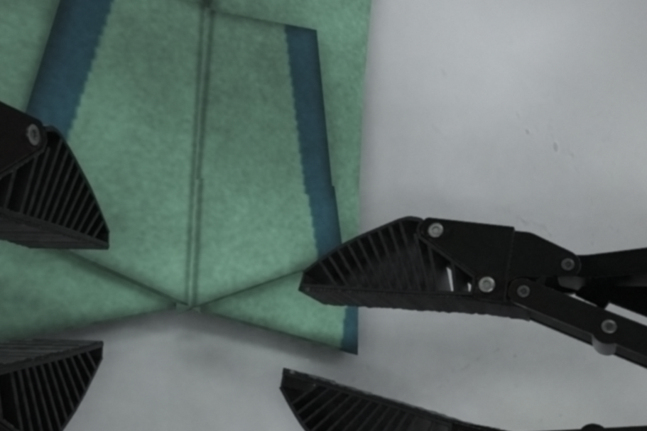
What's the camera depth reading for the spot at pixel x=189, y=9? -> 24.0 cm.
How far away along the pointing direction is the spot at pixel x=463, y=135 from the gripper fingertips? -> 14.7 cm.
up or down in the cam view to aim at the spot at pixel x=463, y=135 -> Up.
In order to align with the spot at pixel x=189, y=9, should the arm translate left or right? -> Right.
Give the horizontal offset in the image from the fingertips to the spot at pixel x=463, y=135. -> 14.2 cm right.
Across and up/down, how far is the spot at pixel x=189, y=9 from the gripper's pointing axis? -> 2.4 cm right and 11.2 cm up.
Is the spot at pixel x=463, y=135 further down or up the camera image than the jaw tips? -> Up.
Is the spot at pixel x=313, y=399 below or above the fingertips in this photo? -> Below.
